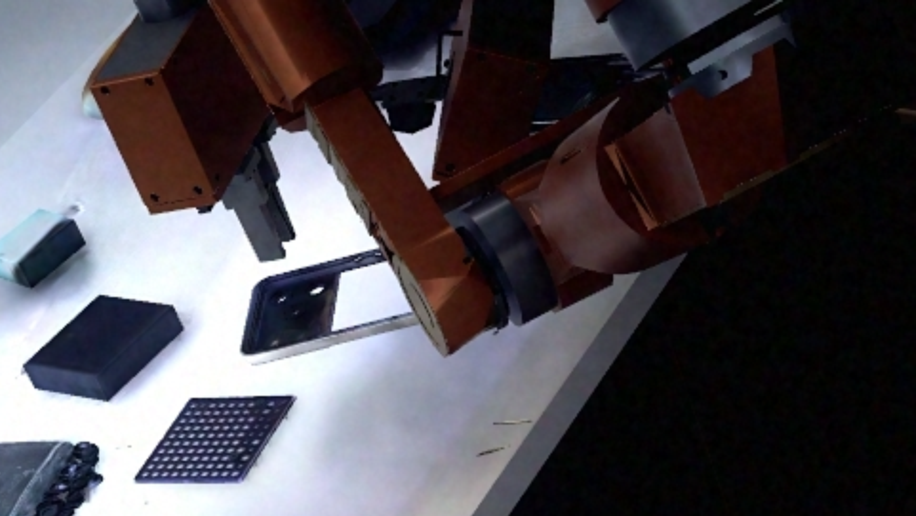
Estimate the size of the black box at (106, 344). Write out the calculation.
Actual size ≈ 8.7 cm
Endpoints: (56, 392), (152, 302)
Apparent size = √((152 − 56)² + (392 − 302)²) = 132 px
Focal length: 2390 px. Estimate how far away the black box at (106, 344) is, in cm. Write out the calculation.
Depth = focal length × actual size ÷ apparent size = 2390 × 8.7 ÷ 132 = 157.5 cm
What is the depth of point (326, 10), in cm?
116.8
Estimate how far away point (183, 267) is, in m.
1.656
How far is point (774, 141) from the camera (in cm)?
72.8
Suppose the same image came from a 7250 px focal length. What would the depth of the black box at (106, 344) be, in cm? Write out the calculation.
Depth = focal length × actual size ÷ apparent size = 7250 × 8.7 ÷ 132 = 477.8 cm
